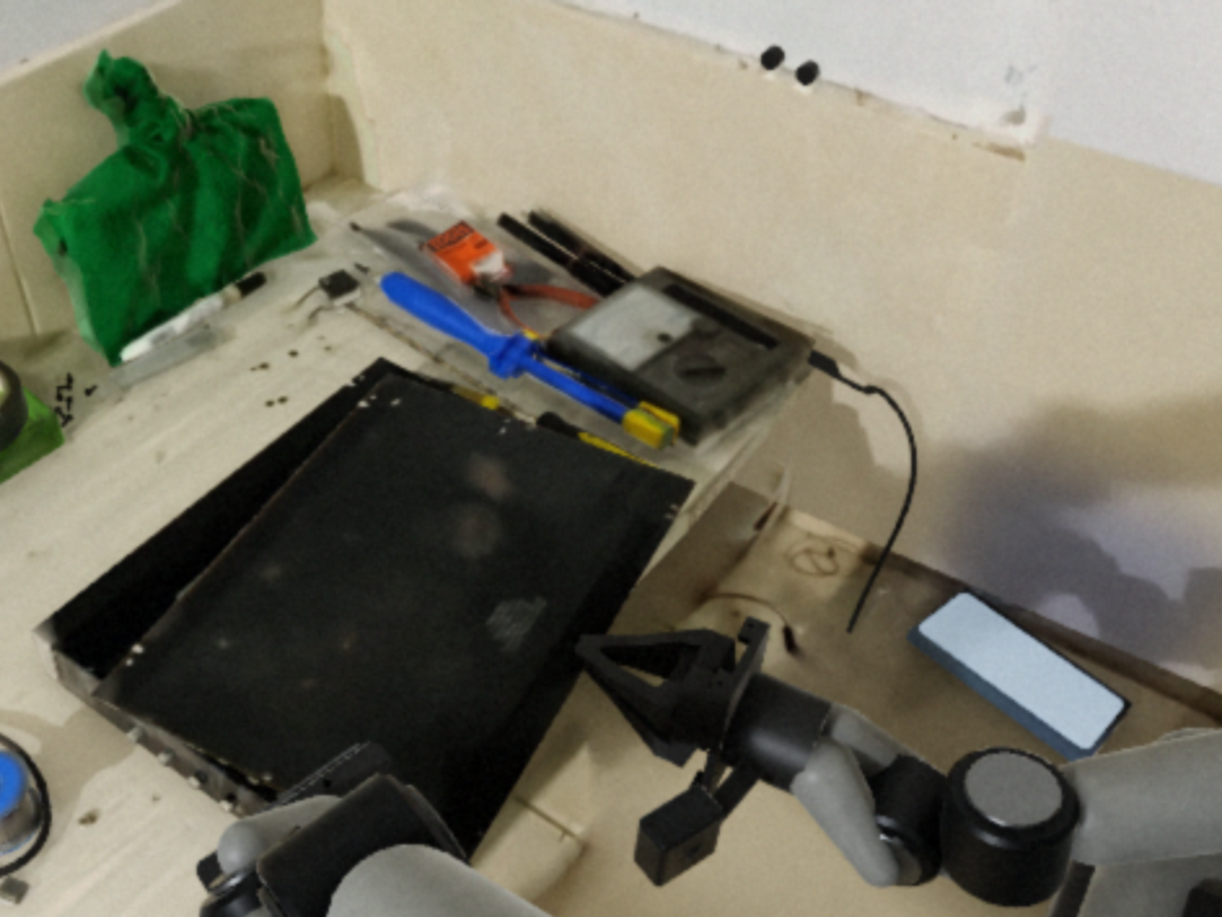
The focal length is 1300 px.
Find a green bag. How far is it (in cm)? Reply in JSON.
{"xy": [104, 242], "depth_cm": 98.7}
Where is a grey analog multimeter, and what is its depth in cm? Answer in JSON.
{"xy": [651, 332], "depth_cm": 102.0}
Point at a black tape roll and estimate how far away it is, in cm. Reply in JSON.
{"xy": [9, 397], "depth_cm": 93.9}
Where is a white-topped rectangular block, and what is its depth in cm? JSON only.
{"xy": [1018, 661], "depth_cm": 103.1}
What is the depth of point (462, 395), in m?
0.979
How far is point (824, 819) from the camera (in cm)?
69.7
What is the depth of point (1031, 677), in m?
1.020
